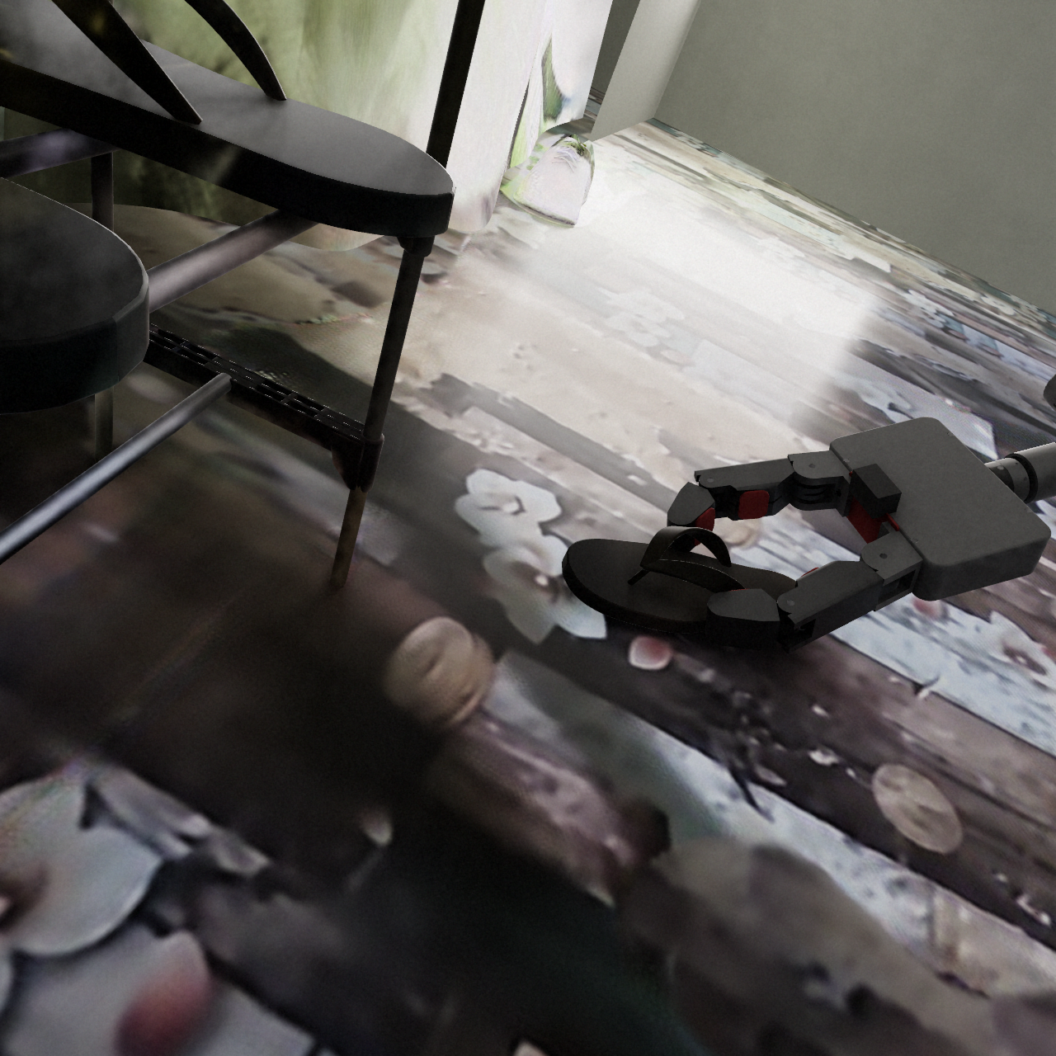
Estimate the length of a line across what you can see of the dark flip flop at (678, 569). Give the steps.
Real size ~ 9.2 cm
Edges: (678, 526), (678, 633)
Size in the image = 633 - 526 = 107 px
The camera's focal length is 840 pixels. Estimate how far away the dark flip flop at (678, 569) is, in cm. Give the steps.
Depth = focal length * real size / size in the image = 840 * 9.2 / 107 = 72.2 cm
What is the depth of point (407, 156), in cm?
35.7
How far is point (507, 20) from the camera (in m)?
0.99
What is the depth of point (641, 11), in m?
1.89
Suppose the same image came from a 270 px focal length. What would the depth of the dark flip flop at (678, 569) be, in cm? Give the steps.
Depth = focal length * real size / size in the image = 270 * 9.2 / 107 = 23.2 cm
